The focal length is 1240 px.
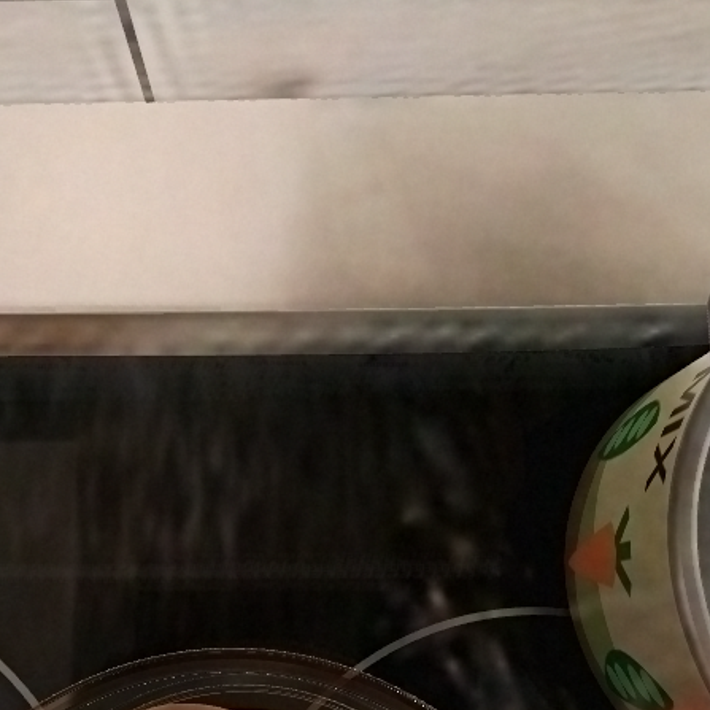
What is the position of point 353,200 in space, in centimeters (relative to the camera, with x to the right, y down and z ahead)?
(0.0, -2.5, 20.0)

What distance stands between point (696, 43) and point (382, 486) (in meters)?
0.082

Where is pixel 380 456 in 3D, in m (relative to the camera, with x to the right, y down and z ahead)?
(0.004, 0.015, 0.187)

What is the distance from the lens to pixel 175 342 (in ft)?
0.619

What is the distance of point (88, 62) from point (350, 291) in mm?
54

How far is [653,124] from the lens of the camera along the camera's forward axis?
205 millimetres

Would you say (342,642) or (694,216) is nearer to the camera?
(342,642)

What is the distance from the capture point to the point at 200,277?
19.6 centimetres

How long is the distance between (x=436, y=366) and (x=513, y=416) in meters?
0.014

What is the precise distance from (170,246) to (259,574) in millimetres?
54

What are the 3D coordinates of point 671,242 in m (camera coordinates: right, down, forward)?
(0.050, -0.018, 0.201)

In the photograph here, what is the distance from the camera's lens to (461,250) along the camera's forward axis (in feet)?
0.652

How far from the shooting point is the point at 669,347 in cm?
19.3

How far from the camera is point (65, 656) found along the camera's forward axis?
0.178m

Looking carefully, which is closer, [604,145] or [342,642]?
[342,642]

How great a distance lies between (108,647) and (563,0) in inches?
4.44

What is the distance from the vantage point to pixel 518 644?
182mm

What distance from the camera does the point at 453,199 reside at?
0.658ft

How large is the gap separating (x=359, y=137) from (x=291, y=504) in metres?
0.061

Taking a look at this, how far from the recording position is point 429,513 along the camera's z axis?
0.608ft
